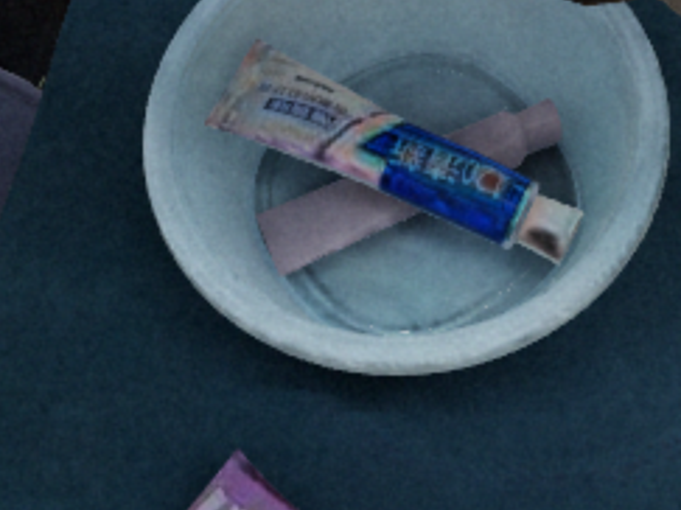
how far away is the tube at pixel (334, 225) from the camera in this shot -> 82.3cm
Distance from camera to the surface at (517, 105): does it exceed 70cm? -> Yes
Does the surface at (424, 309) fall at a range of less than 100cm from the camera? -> Yes
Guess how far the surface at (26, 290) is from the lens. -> 84.9cm
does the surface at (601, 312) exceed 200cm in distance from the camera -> No
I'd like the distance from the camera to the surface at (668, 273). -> 81.2cm
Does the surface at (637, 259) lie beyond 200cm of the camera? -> No
